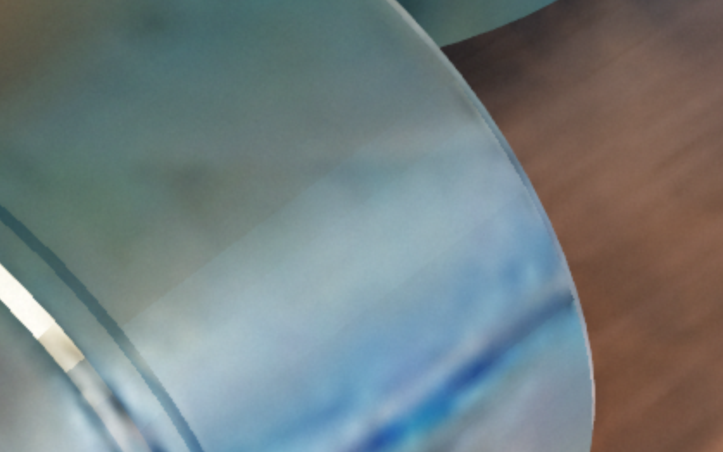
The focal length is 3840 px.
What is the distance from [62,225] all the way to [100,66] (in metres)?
0.016

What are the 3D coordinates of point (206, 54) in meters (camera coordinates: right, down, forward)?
(-0.013, -0.014, 0.323)

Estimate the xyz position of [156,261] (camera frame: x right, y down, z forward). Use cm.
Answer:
(-1.7, 0.3, 31.3)

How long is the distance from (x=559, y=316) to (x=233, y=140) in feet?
0.117

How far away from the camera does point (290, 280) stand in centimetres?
31.9

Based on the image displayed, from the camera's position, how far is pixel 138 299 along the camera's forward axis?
31.2cm

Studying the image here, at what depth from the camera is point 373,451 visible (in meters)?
0.324

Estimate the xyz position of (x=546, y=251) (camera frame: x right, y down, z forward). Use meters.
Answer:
(0.016, 0.002, 0.334)

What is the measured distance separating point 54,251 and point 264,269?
1.8 centimetres

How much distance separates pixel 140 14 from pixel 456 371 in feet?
0.133

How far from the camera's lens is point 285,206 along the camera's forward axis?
320 mm

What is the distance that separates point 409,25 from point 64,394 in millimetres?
47

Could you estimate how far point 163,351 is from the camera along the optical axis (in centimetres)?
31.2

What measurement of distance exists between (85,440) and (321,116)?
0.119ft

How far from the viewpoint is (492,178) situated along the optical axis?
1.084 feet

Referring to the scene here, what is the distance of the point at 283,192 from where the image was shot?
0.320m

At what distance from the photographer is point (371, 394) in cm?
32.3

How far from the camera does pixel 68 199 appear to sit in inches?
12.32
